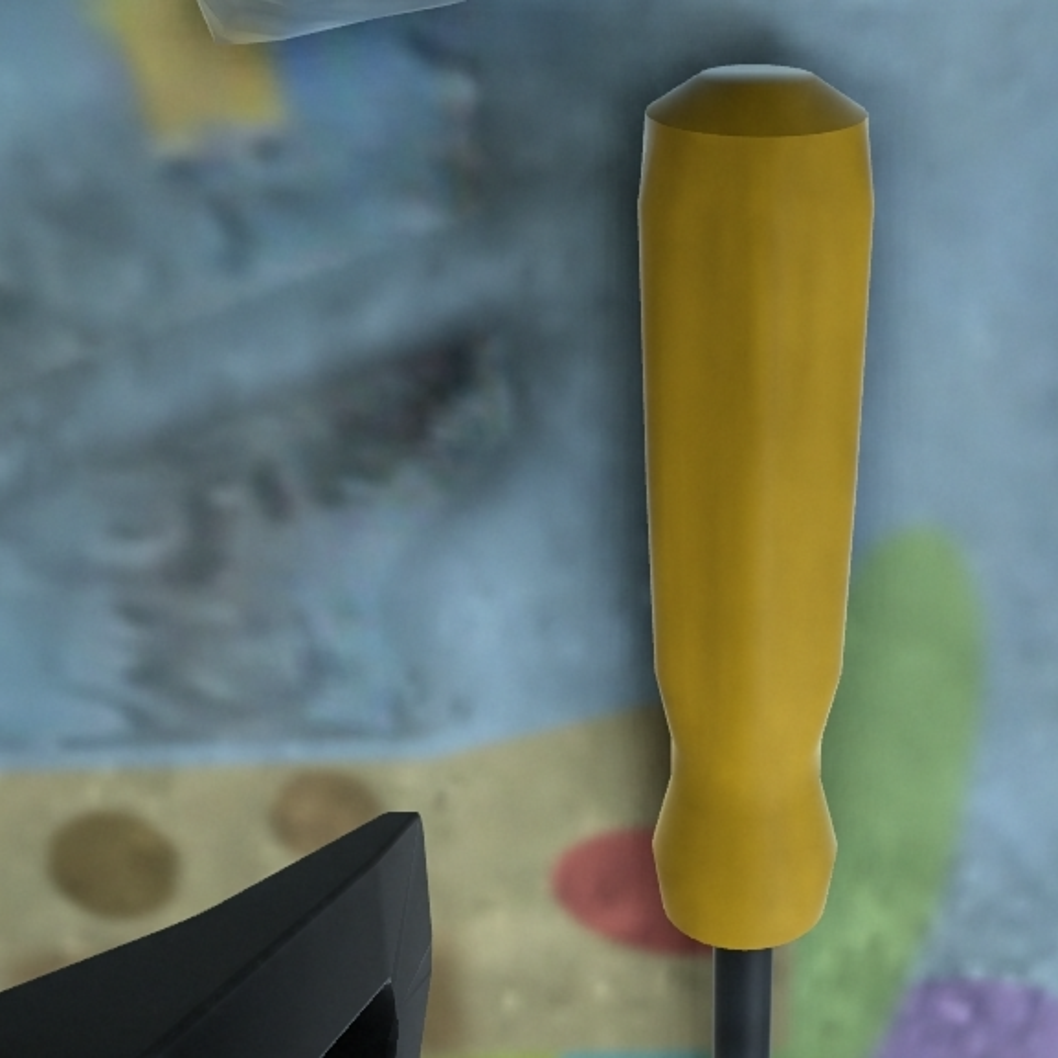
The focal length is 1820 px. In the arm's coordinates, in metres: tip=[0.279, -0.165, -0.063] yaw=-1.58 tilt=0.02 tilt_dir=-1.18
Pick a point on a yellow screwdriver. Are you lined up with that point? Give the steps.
Yellow screwdriver: pixel (744, 202)
Spot straight below the gripper: (791, 704)
Offset right in the image ≈ -0.004 m
Offset up in the image ≈ 0.048 m
Image right, in the arm's axes = (cos(yaw), sin(yaw)) = (cos(-1.58), sin(-1.58)) = (-0.009, -1.000)
Image up, in the arm's axes = (-sin(yaw), cos(yaw)) = (1.000, -0.009)
Move = offset right × image right + offset up × image up = -0.004 × (-0.009, -1.000) + 0.048 × (1.000, -0.009) = (0.048, 0.004) m
Goal = tip + move = (0.279, -0.165) + (0.048, 0.004) = (0.327, -0.161) m
Distance to move = √(0.048² + 0.004²) = 0.048 m
Lined up (within 0.02 m)? 0.048 ≥ 0.02, so no
